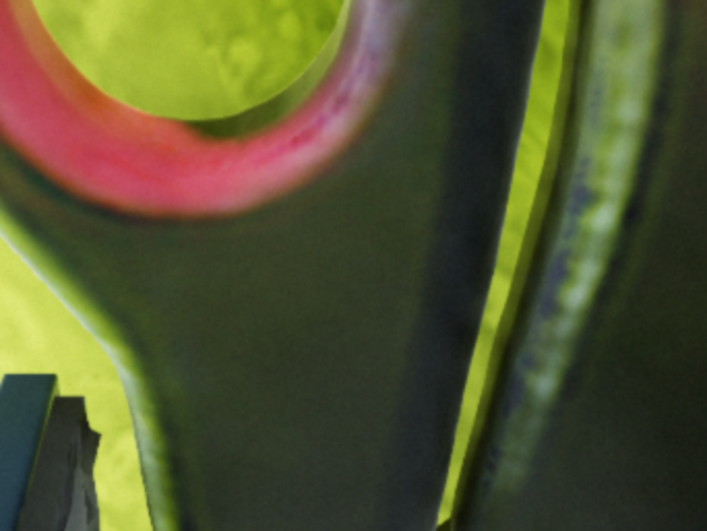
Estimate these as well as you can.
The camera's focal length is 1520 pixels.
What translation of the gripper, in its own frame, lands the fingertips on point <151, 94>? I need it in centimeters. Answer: left: 2.1 cm / up: 2.3 cm / forward: 2.5 cm
